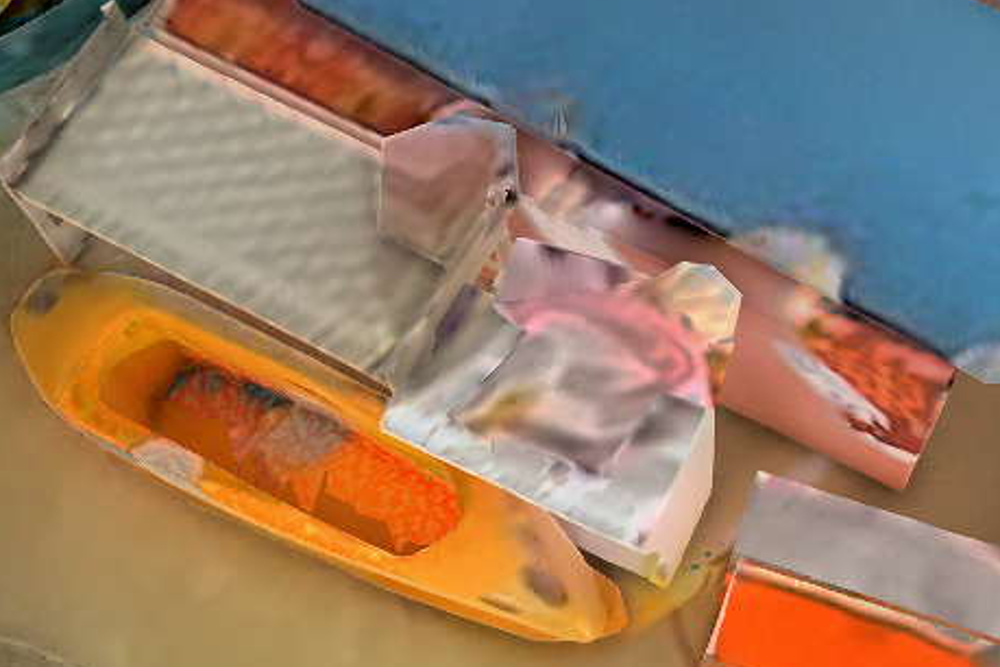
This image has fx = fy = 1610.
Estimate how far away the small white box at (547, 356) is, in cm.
57.1
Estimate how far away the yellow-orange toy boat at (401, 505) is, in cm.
64.5
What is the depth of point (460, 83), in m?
0.595
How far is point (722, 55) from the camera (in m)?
0.598
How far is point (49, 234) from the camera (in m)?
0.624
